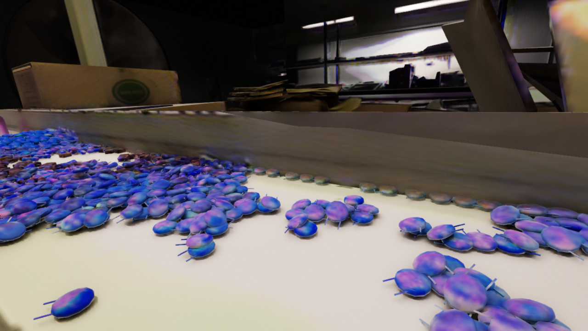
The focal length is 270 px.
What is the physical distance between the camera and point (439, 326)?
74 millimetres

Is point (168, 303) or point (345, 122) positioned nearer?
point (168, 303)

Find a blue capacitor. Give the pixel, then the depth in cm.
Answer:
(60, 214), 15.4 cm

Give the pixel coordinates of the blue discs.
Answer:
(568,225)

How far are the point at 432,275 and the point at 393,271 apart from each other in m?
0.01

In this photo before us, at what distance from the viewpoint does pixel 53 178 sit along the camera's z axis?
0.23 metres

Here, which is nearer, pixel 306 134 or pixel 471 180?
pixel 471 180

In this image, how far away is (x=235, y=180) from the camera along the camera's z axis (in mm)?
193

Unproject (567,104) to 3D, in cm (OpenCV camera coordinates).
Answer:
(15.6, -3.5, 15.1)

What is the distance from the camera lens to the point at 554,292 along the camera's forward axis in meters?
0.09

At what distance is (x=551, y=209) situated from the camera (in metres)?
0.13

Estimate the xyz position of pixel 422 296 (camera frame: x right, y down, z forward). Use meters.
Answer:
(0.044, 0.045, 0.091)

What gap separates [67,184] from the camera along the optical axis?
198 millimetres

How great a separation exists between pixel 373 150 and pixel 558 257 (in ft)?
0.32

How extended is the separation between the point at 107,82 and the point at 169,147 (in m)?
0.39

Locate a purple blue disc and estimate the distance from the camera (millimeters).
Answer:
(415, 226), 120 millimeters

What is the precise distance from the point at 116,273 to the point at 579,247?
0.615 feet

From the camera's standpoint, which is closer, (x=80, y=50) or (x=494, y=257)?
(x=494, y=257)

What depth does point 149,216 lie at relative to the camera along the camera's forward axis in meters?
0.16

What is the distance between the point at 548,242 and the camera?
0.359 feet
